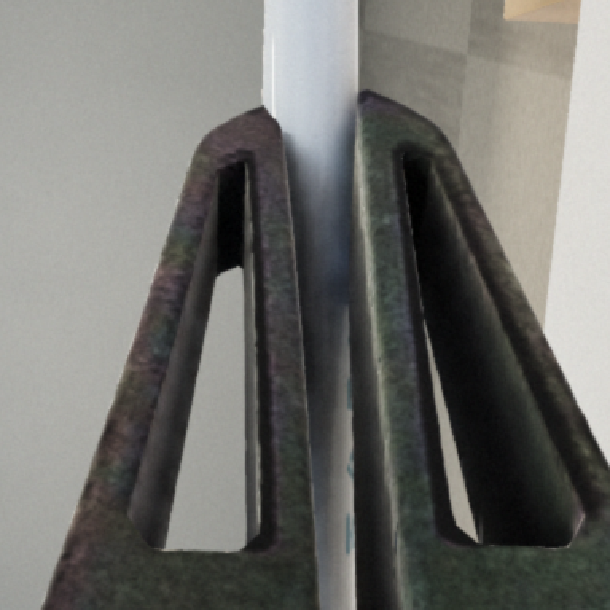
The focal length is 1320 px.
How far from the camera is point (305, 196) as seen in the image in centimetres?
11.6

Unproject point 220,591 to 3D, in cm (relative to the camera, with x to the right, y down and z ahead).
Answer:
(-0.5, 1.6, 7.4)

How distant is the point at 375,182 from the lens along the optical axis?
10.8cm

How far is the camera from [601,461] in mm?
84

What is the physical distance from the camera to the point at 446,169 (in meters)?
0.110

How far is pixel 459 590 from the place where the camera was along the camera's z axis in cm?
7.5

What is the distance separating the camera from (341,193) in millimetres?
117

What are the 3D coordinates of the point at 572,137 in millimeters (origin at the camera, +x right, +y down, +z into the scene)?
(141, -88, 706)

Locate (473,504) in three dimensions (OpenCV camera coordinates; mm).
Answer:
(13, 15, 104)

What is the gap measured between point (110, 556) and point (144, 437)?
0.010 metres

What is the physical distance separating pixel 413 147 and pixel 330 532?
0.034 metres

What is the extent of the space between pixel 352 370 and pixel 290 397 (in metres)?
0.022

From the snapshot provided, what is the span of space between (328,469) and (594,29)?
0.602 metres

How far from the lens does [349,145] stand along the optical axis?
0.119m

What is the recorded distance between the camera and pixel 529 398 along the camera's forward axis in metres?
0.089

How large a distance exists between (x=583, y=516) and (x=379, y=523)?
13 mm

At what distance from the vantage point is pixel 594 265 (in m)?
0.665
